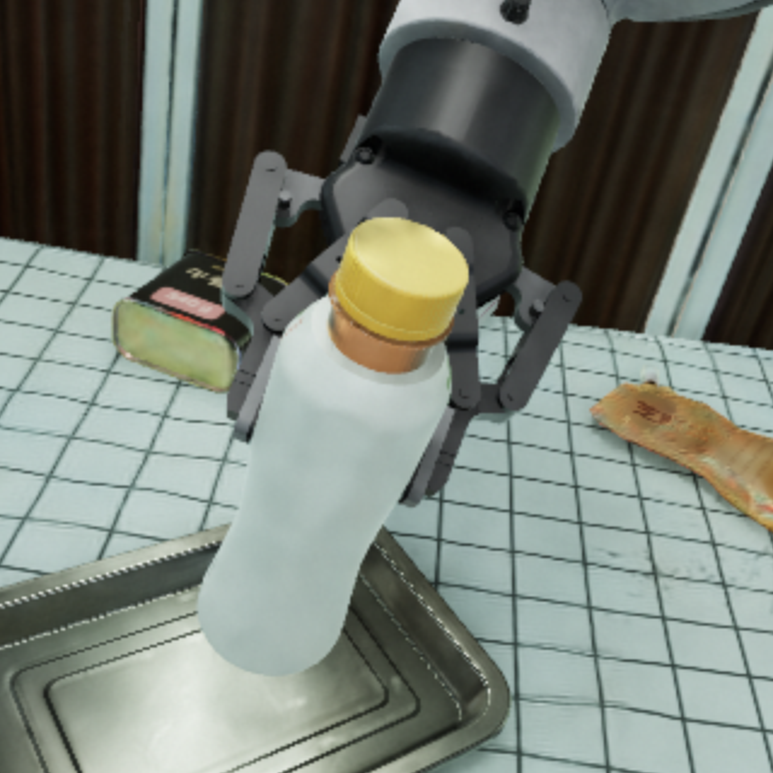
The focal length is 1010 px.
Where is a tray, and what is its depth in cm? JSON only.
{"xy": [134, 747], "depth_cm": 45.1}
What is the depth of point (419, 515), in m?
0.622
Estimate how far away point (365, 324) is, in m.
0.309
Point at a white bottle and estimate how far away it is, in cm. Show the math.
Pixel: (295, 600)
Endpoints: (248, 454), (390, 510)
Size in the image = √((390 − 248)² + (510 − 454)²) = 153 px
True size ≈ 5.5 cm
Distance from the camera = focal length × true size / size in the image = 1010 × 5.5 / 153 = 36.3 cm
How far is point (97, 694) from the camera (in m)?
0.469
